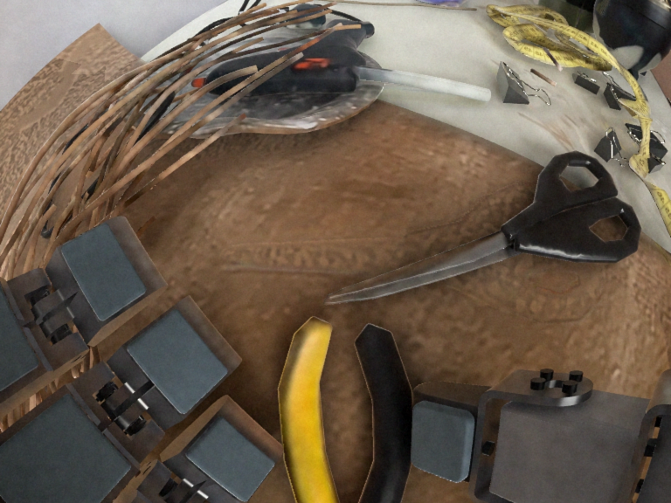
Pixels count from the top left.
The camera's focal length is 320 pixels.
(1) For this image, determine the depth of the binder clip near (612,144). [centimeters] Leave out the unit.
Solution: 14.7
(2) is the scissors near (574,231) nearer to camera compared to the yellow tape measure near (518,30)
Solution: yes
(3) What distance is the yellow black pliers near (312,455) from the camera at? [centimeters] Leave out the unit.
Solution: 8.4
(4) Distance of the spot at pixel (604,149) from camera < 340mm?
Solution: yes
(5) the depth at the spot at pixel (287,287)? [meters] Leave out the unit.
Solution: 0.122
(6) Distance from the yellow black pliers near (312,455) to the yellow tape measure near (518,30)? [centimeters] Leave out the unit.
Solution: 33.6
